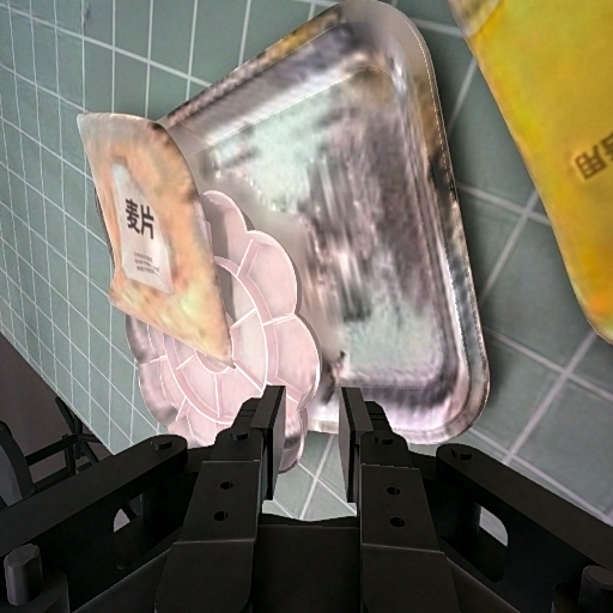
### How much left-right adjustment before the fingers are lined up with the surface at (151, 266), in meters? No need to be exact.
0.10 meters left

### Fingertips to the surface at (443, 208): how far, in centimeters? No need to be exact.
around 9 centimeters

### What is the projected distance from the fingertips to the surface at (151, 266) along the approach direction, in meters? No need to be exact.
around 0.11 meters

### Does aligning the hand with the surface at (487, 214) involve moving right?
yep

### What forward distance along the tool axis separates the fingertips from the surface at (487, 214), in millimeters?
around 25 millimeters

